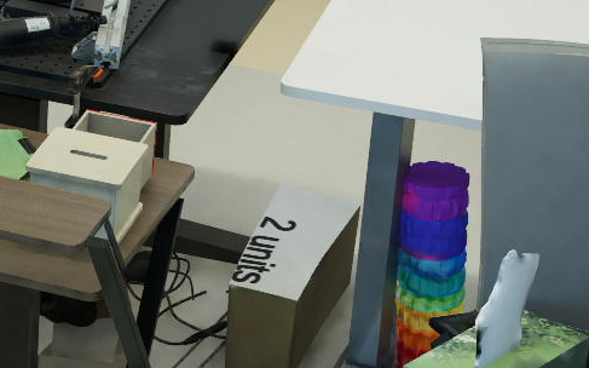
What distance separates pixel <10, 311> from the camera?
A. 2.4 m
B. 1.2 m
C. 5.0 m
C
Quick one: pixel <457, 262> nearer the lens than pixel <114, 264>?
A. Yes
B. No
B
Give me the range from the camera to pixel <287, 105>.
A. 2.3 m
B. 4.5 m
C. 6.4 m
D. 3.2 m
C
